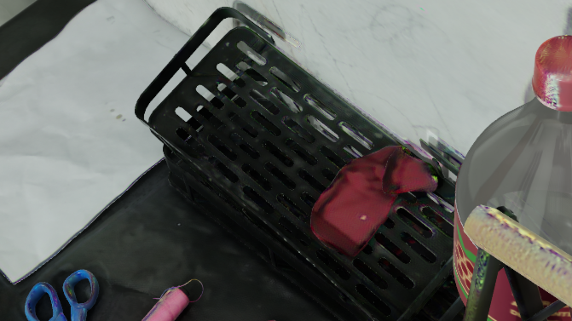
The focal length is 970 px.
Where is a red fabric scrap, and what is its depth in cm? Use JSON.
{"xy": [371, 192], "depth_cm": 80.1}
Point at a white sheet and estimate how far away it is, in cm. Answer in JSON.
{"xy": [81, 100], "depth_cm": 97.1}
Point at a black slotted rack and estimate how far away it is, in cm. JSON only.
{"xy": [424, 284], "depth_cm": 76.2}
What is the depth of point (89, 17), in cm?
102.0
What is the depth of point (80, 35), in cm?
101.3
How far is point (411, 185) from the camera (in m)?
0.787
